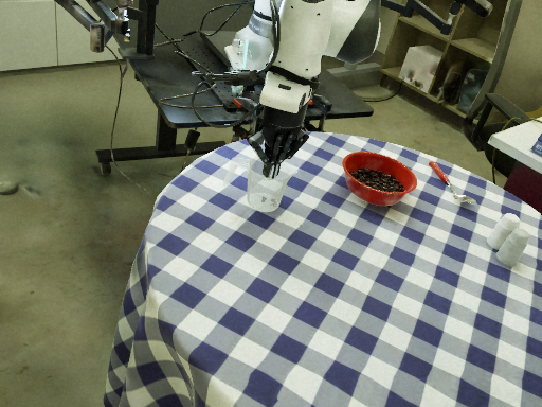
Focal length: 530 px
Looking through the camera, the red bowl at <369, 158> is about 119 centimeters away.
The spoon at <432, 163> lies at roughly 130 centimeters from the camera.
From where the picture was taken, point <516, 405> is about 77 centimeters away.
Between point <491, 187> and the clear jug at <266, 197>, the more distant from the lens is point <491, 187>.
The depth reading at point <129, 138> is 256 centimeters.
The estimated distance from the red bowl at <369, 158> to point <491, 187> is 33 centimeters.
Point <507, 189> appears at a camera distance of 155 centimeters.
